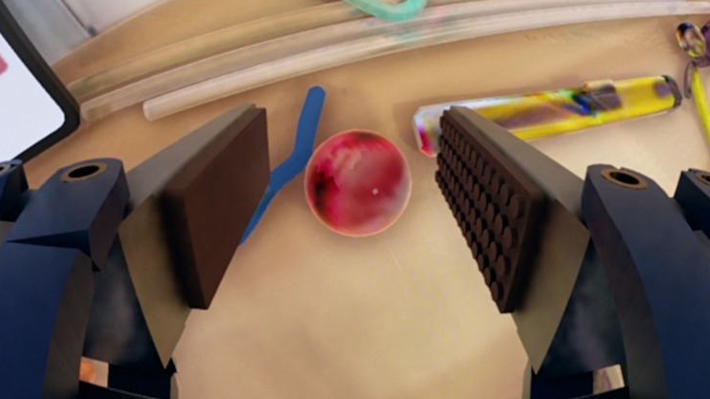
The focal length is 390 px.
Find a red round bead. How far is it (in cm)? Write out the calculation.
Location: (346, 168)
Edge pixels: (320, 145), (396, 221)
Size in pixels = sqrt((396 - 320)**2 + (221 - 145)**2) = 107 px
True size ~ 2.7 cm
Depth = focal length * true size / size in pixels = 390 * 2.7 / 107 = 9.8 cm
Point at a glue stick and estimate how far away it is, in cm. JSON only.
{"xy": [81, 90], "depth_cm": 12.7}
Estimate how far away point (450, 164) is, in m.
0.087
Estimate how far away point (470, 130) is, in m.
0.074
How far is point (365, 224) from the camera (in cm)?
9.6
